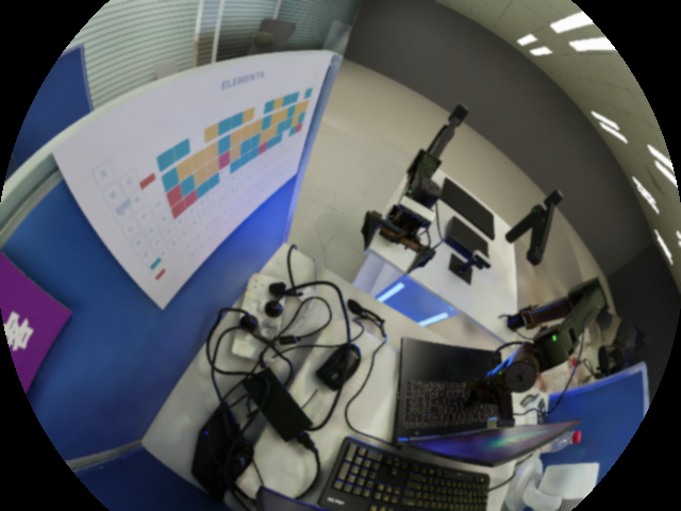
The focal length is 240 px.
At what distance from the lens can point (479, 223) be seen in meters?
0.968

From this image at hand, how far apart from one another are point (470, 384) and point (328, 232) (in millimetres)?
1390

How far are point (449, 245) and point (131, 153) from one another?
0.901m

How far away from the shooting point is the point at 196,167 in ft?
0.529

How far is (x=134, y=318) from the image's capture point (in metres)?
0.168

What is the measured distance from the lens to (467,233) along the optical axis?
0.840 metres

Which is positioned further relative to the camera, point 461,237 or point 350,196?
point 350,196

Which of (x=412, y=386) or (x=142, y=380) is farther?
(x=412, y=386)

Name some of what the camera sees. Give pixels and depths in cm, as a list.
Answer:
- black computer mouse (332,369): 38.5 cm
- power supply (277,413): 31.9 cm

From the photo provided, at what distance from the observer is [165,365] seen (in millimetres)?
270

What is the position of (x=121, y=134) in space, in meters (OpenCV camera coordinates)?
(-0.122, -0.067, 0.080)

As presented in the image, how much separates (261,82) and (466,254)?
0.858 meters

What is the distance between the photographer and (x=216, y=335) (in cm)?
42.3

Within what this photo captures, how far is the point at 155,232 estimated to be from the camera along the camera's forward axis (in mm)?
153

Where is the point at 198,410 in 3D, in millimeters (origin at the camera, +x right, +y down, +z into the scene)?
(-273, 298, 331)

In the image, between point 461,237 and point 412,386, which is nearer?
point 412,386

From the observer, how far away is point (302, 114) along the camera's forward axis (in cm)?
27.0

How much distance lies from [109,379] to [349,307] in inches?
19.19
